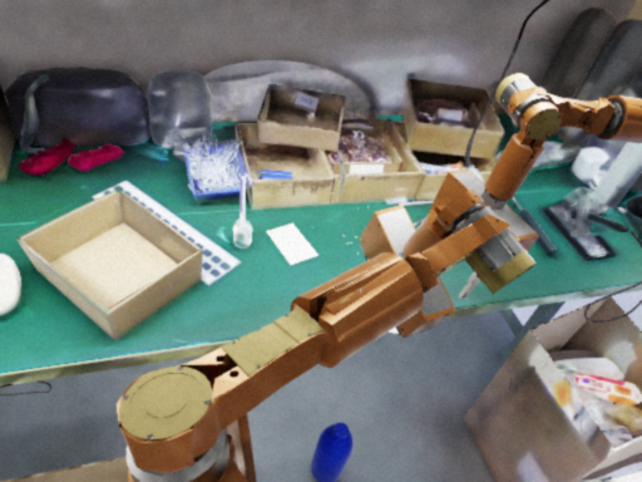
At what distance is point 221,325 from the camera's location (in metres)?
0.756

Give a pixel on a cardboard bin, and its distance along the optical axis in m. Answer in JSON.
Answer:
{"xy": [373, 192], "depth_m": 1.020}

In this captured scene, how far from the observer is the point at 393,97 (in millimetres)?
1280

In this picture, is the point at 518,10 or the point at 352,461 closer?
the point at 518,10

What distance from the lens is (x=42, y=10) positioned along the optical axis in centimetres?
92.8

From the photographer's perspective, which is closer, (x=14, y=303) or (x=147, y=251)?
(x=14, y=303)

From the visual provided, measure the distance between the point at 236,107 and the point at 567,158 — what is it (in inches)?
33.96

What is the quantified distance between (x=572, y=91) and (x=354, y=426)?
1130mm

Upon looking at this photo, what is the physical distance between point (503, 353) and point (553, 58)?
0.991 metres

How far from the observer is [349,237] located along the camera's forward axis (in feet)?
3.095

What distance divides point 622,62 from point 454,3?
44.1 centimetres

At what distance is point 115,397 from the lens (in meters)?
1.422

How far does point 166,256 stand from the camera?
0.832m

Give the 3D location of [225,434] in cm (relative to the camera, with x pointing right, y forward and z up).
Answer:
(-6.3, 31.6, -12.8)

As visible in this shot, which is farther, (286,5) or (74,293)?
(286,5)

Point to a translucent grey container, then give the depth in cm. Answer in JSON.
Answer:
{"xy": [176, 93], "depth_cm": 97.4}

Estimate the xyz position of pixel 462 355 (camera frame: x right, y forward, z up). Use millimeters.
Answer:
(504, 1711, -410)

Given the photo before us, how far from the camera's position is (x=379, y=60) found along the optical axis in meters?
1.193

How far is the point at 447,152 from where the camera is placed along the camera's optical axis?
1093mm
